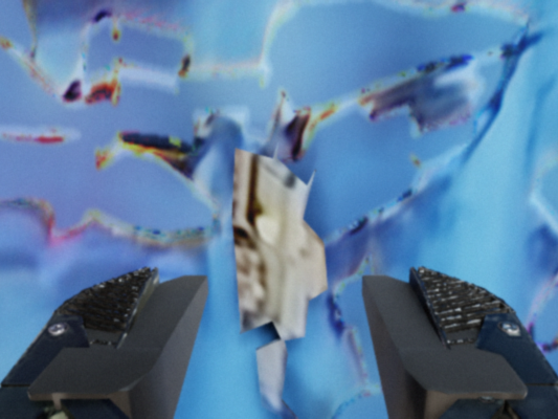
1. Pixel (148, 365) and pixel (193, 320): how much farther off is the second one? (Unit: mm)
47 mm
2. How far is pixel (267, 158) from where the picture was taken? (Unit: mm)
216 mm
3. Can you tell how far pixel (64, 371) is from the camera? (Unit: mm)
120 mm
4. Tell me the distance from the viewpoint to pixel (407, 292). (Unit: mm)
171 mm
5. Hey, which is nearer the camera, pixel (447, 346) or pixel (199, 301)?
pixel (447, 346)
